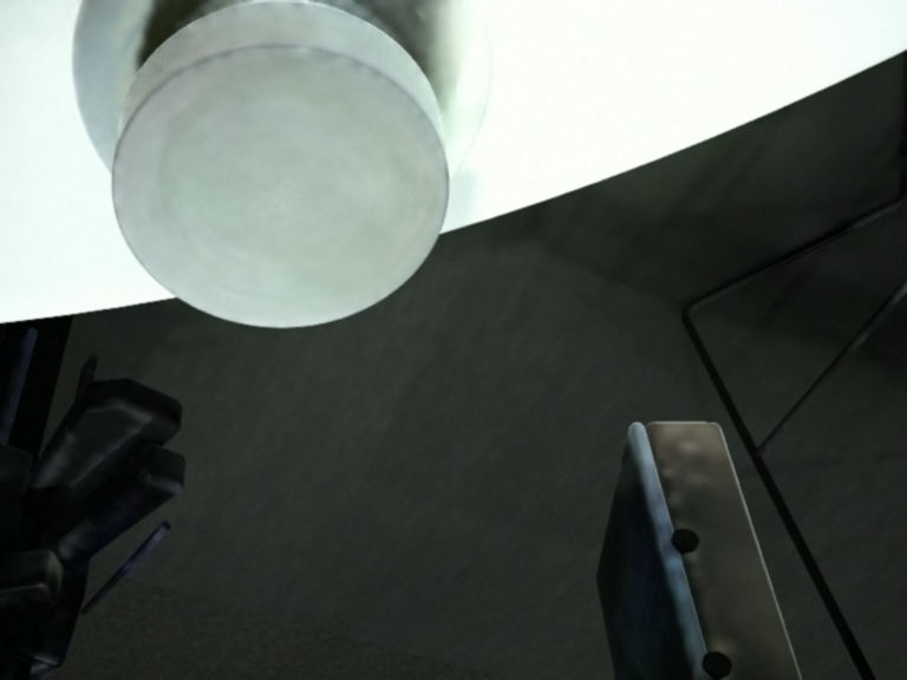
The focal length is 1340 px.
am I lined up on the spot at pixel (441,37) to within 50 mm
(yes/no) Answer: yes
The gripper needs to line up with the white cap at (337,159); what side-to-side move does that take? Answer: Should be 9 mm to the right.
How far is the white cap at (337,159) in front of your fingers, counting only the gripper's forward direction? Answer: Close to 43 mm.
